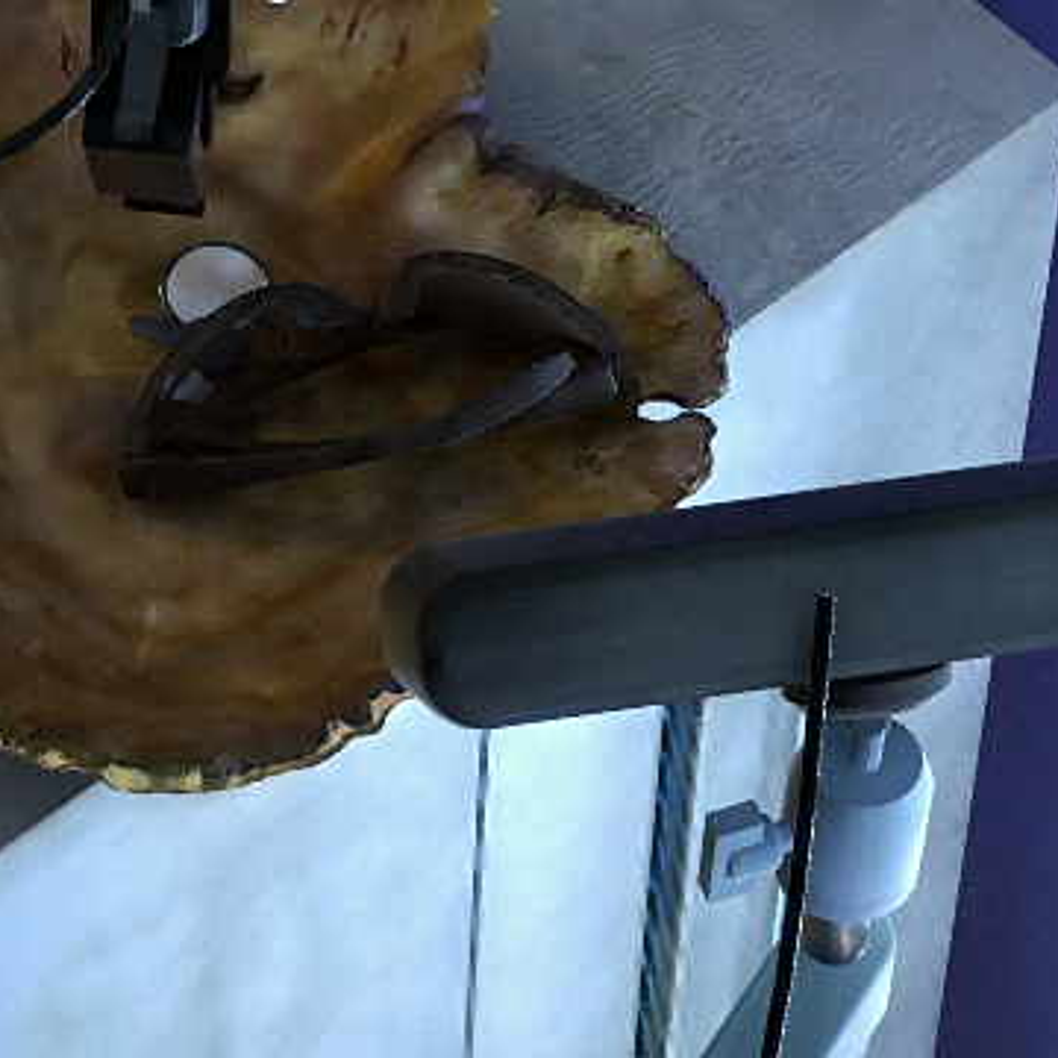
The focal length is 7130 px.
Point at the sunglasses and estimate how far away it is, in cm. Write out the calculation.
Location: (465, 292)
Endpoints: (129, 415), (598, 312)
Size in pixels = √((598 − 129)² + (415 − 312)²) = 480 px
True size ≈ 12.6 cm
Depth = focal length × true size ÷ size in pixels = 7130 × 12.6 ÷ 480 = 187.2 cm
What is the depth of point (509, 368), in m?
1.880
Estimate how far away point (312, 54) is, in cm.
193.5
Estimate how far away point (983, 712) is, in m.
2.226
